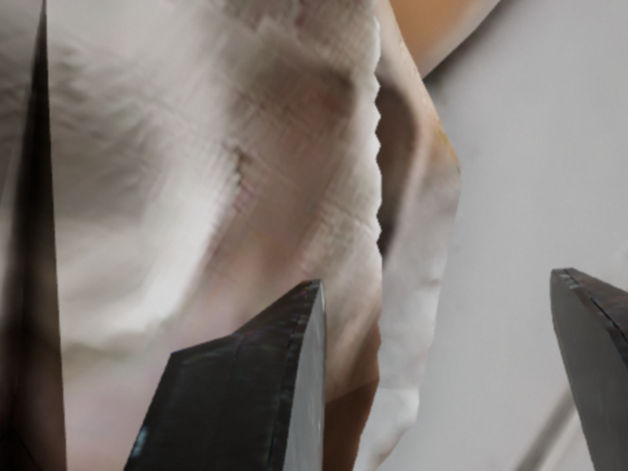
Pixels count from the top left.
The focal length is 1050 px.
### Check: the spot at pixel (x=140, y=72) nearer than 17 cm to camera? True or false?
True.

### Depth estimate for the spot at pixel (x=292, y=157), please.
~13.5 cm.

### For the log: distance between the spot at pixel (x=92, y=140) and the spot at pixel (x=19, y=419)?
~4.2 cm.

